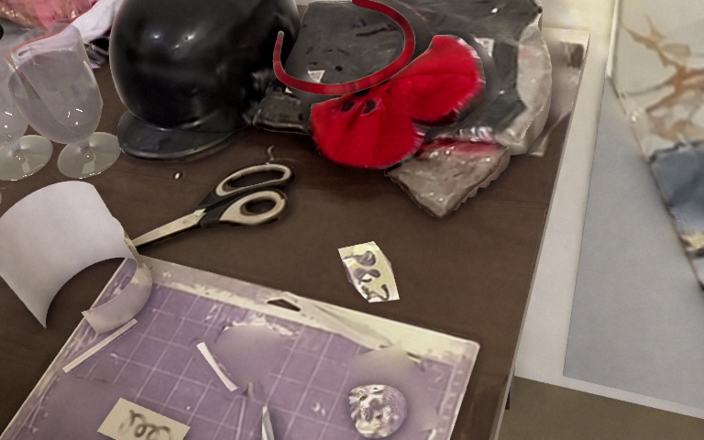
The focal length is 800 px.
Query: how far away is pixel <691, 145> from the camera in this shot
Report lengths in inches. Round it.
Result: approximately 36 inches
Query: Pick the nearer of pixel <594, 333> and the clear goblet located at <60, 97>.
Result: the clear goblet located at <60, 97>
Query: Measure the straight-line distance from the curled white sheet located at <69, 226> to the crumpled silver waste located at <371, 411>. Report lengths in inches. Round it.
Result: approximately 12 inches
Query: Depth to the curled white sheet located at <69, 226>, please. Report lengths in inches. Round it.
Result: approximately 27 inches
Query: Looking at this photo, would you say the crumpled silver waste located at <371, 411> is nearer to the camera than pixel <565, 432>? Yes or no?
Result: yes
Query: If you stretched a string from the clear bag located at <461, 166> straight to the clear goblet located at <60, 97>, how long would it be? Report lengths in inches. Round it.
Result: approximately 14 inches
